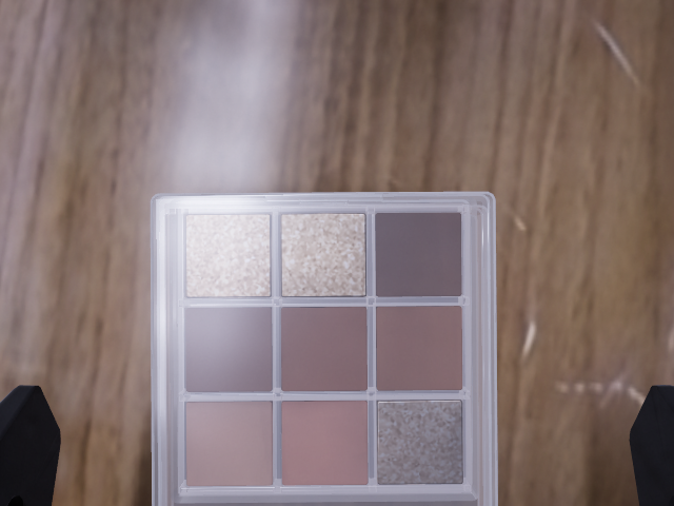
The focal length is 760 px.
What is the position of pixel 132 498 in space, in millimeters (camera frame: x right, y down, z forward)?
(-44, 52, 162)

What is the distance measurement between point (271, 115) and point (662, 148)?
0.084m

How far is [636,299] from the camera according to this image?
0.534 feet

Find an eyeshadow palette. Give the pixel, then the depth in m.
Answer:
(364,353), 0.150 m

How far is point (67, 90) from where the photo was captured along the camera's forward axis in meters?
0.162

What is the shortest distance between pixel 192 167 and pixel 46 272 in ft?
0.125

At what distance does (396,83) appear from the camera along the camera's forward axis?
0.163m

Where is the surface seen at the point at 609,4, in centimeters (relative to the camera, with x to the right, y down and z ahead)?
(5.8, -5.3, 16.3)

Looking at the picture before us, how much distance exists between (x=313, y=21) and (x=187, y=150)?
3.8 centimetres

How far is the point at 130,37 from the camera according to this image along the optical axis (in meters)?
0.162

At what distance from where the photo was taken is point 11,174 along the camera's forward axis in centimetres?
16.2

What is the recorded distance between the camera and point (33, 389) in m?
0.108

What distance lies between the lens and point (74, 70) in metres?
0.162

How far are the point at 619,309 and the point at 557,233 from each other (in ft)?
0.069

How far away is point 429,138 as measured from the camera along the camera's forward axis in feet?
0.534
